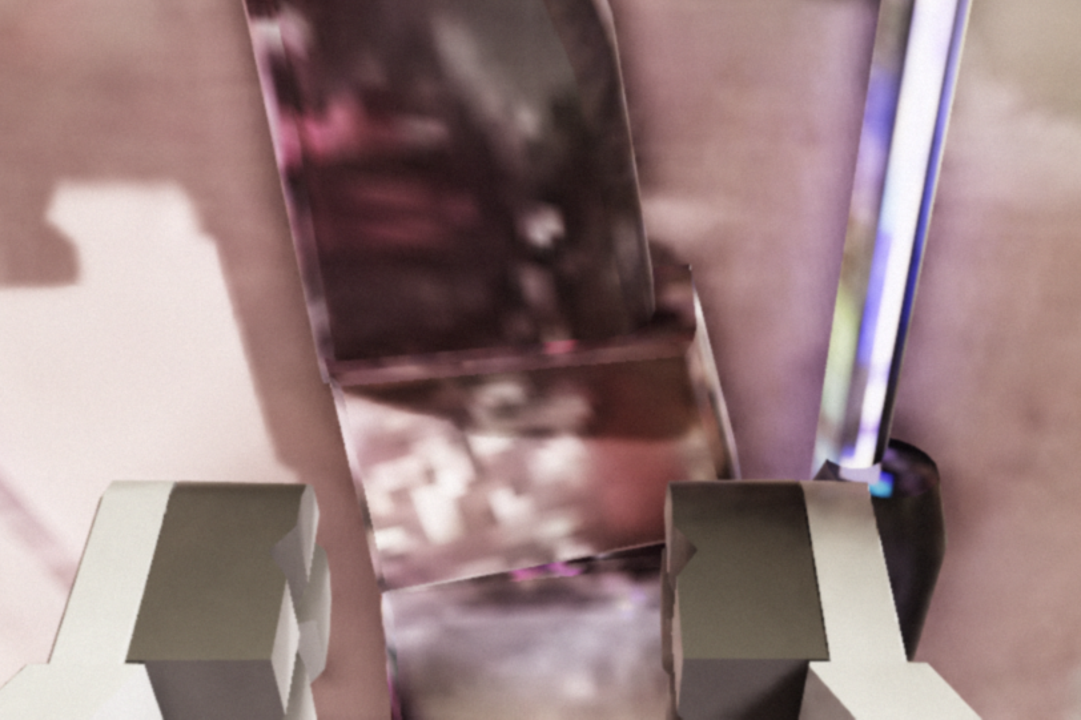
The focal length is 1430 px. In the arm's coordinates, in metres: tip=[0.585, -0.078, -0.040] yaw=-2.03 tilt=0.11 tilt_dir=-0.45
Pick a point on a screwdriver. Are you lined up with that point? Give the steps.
Screwdriver: at (903, 505)
Going straight down, the gripper lands at: (499, 425)
Error right in the picture ≈ 0.036 m
Error up in the picture ≈ -0.010 m
Picture right, in the arm's axes = (cos(yaw), sin(yaw)) = (cos(-2.03), sin(-2.03)) = (-0.443, -0.896)
Picture up, in the arm's axes = (-sin(yaw), cos(yaw)) = (0.896, -0.443)
Move = error right · picture right + error up · picture up = 0.036 · (-0.443, -0.896) + (-0.010) · (0.896, -0.443) = (-0.025, -0.028) m
Target = tip + move = (0.585, -0.078) + (-0.025, -0.028) = (0.560, -0.106) m
Distance to move = √((-0.025)² + (-0.028)²) = 0.038 m
Lined up (within 0.02 m)? 0.038 ≥ 0.02, so no
